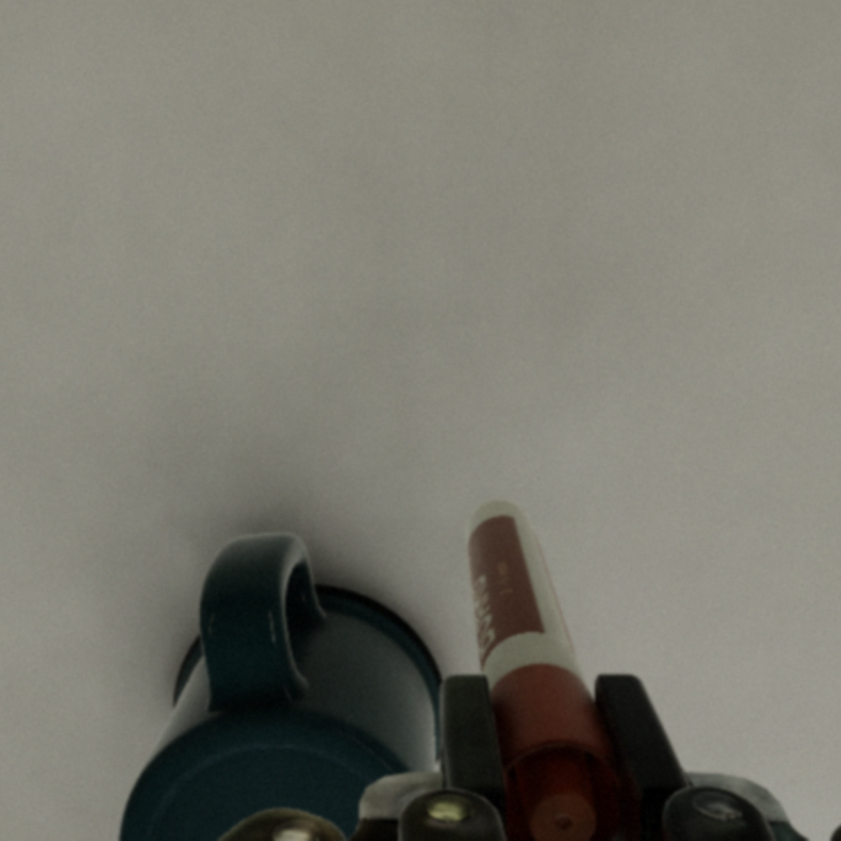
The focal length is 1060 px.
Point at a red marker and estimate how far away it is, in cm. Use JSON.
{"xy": [514, 601], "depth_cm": 19.9}
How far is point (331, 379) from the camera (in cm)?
37.8
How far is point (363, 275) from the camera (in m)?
0.370
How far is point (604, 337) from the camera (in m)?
0.373
